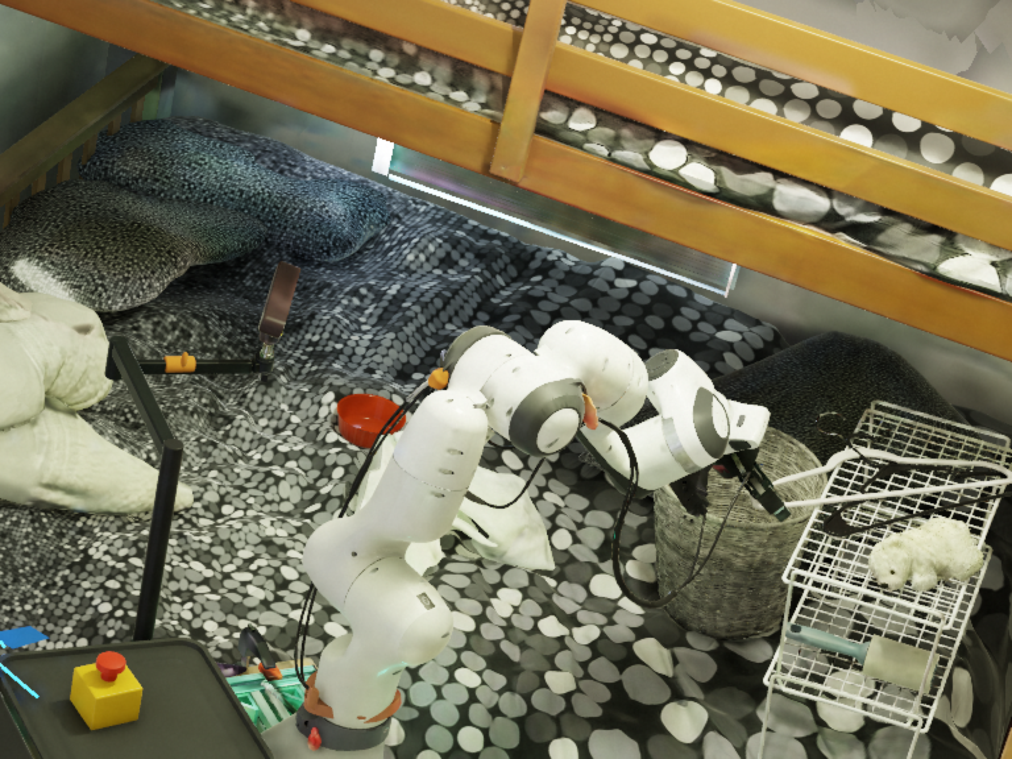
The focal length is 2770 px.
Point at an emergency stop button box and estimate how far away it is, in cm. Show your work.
Location: (103, 702)
Edge pixels: (76, 710), (135, 677)
Span in the image = √((135 - 76)² + (710 - 677)²) = 68 px
True span ≈ 8.8 cm
Distance = focal length × true span / span in the image = 2770 × 8.8 / 68 = 358.5 cm
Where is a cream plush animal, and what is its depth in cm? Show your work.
Location: (915, 548)
Edge pixels: (869, 568), (977, 542)
Span in the image = √((977 - 869)² + (568 - 542)²) = 111 px
True span ≈ 17.1 cm
Distance = focal length × true span / span in the image = 2770 × 17.1 / 111 = 426.7 cm
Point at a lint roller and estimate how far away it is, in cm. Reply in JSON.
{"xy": [890, 668], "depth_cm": 411.7}
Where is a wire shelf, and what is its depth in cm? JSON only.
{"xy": [961, 594], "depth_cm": 403.6}
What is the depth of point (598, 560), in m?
4.598
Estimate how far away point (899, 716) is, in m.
4.282
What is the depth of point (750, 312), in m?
5.462
